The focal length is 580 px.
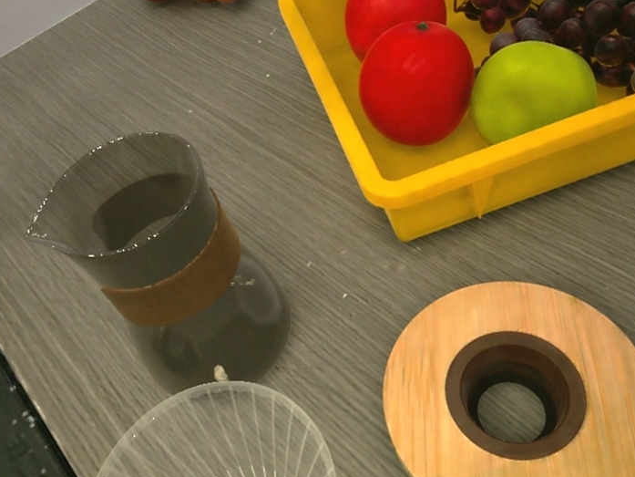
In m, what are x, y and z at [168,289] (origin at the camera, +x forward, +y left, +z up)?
(0.252, 0.065, -0.022)

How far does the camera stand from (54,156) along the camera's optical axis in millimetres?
498

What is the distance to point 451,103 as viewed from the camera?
369 millimetres

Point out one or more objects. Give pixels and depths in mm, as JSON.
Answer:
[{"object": "clear glass carafe", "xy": [120, 192], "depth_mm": 288}, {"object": "red tomato", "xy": [435, 90], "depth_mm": 362}, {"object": "wooden ring stand", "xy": [554, 326], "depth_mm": 280}]

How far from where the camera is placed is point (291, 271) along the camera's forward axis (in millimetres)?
369

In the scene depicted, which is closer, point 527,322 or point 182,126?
point 527,322

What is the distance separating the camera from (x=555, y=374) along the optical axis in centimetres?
27.1

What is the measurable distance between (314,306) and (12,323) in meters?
0.21

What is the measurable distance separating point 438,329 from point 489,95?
150mm

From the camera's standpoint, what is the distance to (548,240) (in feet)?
1.12

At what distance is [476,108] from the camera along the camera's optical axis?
0.36 meters

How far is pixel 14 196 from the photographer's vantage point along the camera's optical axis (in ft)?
1.56

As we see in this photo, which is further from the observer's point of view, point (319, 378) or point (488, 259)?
point (488, 259)

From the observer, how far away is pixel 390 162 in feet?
1.33

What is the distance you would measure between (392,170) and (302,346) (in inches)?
5.56

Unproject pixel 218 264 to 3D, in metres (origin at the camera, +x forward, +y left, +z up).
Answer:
(0.266, 0.045, -0.012)

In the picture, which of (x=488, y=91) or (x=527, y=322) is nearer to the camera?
(x=527, y=322)

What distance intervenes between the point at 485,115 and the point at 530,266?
3.82 inches
